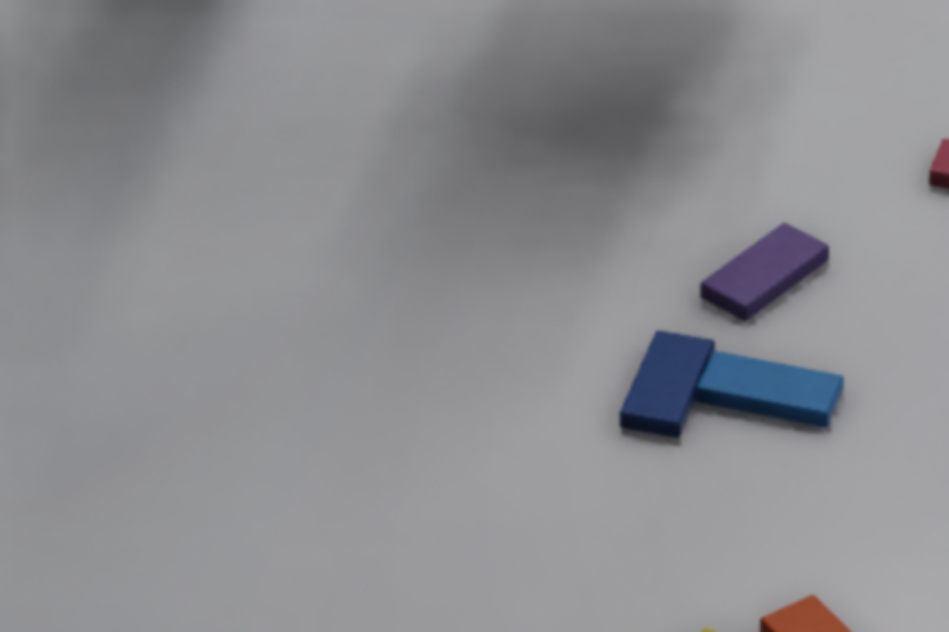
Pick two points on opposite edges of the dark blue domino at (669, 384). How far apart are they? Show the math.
Physical span ≈ 2.0 cm
Edges: (638, 372), (695, 394)
Span in pixels = √((695 - 638)² + (394 - 372)²) = 61 px
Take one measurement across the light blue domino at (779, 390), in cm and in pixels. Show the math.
Physical span ≈ 4.4 cm
Edges: (701, 375), (838, 402)
Span in pixels = √((838 - 701)² + (402 - 375)²) = 140 px
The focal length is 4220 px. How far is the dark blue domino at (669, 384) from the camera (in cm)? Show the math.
Distance from the camera = focal length · physical span / span in pixels = 4220 · 2.0 / 61 = 138.4 cm
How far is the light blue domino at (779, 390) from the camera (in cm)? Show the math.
Distance from the camera = focal length · physical span / span in pixels = 4220 · 4.4 / 140 = 132.6 cm
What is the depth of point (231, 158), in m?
1.420
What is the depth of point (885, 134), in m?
1.434
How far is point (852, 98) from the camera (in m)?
1.449
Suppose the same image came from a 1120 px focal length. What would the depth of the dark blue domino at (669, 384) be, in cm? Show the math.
Distance from the camera = focal length · physical span / span in pixels = 1120 · 2.0 / 61 = 36.7 cm
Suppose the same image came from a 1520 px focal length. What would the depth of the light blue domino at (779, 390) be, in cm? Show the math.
Distance from the camera = focal length · physical span / span in pixels = 1520 · 4.4 / 140 = 47.8 cm
